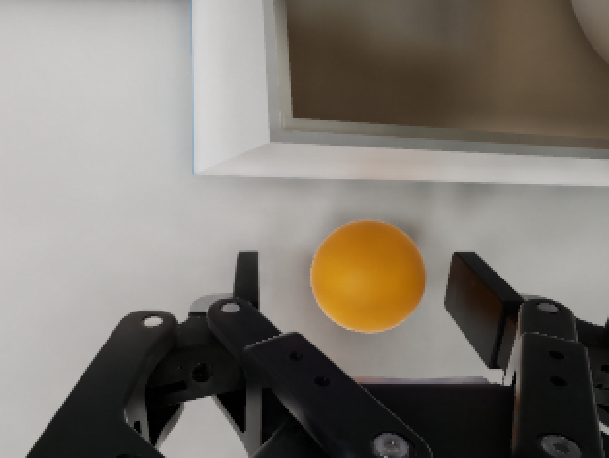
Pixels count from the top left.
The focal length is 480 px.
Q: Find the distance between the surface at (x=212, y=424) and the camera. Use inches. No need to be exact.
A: 7 inches
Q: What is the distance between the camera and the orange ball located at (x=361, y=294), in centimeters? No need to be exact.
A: 16 centimeters
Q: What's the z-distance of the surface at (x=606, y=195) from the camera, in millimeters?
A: 230 millimeters
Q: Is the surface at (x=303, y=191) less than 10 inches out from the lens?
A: yes
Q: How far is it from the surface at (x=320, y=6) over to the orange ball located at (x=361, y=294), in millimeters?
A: 107 millimeters
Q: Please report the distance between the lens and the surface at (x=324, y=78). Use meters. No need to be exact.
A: 0.19 meters
